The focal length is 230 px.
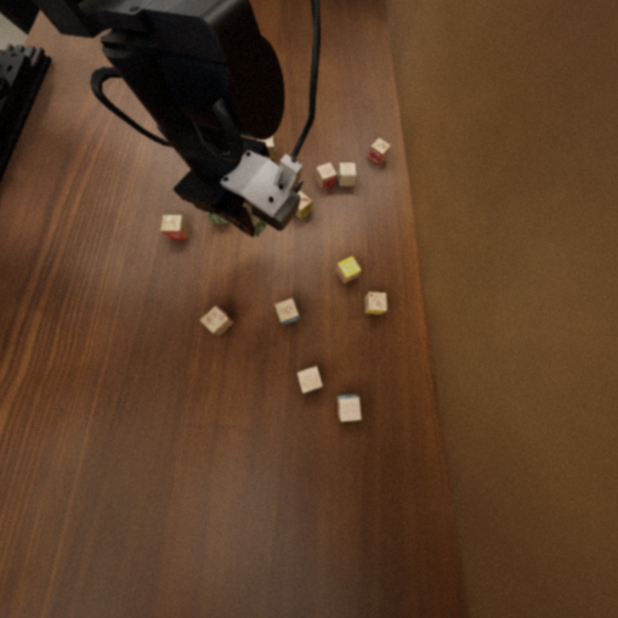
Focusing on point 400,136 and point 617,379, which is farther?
point 400,136

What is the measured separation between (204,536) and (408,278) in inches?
18.83

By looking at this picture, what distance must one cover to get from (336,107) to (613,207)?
54.1cm

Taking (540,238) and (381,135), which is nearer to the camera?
(540,238)

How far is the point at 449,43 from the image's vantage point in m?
0.29

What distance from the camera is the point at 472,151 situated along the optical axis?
260 millimetres

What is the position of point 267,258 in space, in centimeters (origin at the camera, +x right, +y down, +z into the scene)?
(-6.4, -9.7, 41.4)

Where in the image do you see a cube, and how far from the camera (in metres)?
(179, 228), 0.395 metres

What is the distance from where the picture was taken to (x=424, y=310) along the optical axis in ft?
1.27

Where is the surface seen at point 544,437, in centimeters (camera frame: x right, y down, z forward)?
(21.6, 11.3, 19.0)

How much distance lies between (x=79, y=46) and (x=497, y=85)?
826 millimetres

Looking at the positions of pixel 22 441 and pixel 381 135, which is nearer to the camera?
pixel 22 441

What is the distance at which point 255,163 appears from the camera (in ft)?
0.81

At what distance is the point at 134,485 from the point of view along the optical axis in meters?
0.35

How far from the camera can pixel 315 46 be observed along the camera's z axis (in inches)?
6.03

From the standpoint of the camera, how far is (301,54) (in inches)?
20.36

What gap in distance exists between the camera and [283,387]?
1.213 ft

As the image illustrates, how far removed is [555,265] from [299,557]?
45.1cm
